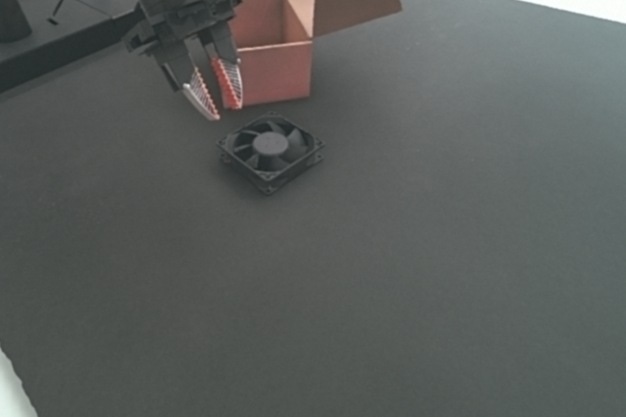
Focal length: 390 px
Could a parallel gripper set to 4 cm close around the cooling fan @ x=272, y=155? no
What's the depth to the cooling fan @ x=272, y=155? about 44.0 cm
